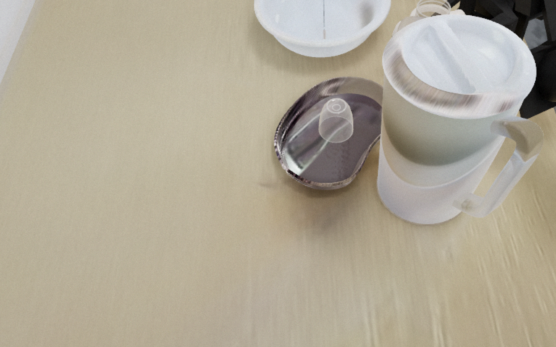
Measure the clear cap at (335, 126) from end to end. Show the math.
Actual span ~ 5.8 cm
Edges: (335, 98), (335, 142)
Span in pixels = 142 - 98 = 44 px
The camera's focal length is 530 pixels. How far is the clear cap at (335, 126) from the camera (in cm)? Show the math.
Depth = focal length * actual span / span in pixels = 530 * 5.8 / 44 = 69.9 cm
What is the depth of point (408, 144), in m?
0.501
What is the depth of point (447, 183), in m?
0.530
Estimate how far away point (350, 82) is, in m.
0.735
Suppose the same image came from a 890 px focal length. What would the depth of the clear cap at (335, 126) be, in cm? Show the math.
Depth = focal length * actual span / span in pixels = 890 * 5.8 / 44 = 117.3 cm
